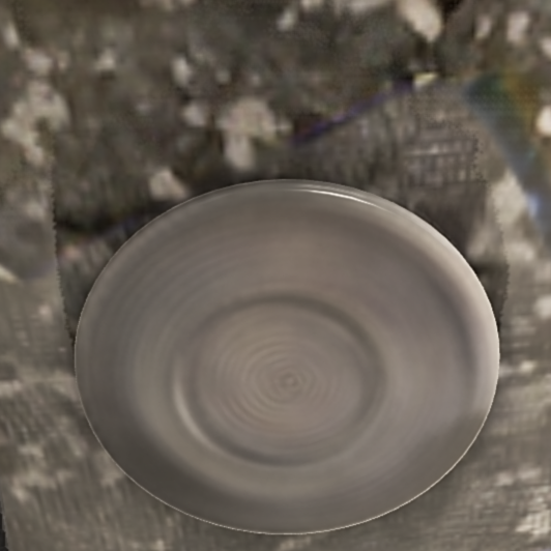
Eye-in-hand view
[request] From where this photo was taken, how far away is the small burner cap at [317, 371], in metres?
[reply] about 0.132 metres
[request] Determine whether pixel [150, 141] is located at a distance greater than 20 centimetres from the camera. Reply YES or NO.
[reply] NO
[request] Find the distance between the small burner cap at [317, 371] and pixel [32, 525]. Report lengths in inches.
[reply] about 2.8 inches
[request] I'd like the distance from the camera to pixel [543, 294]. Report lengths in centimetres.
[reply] about 12.8 centimetres
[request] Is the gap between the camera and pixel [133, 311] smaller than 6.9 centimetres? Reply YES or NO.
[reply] NO
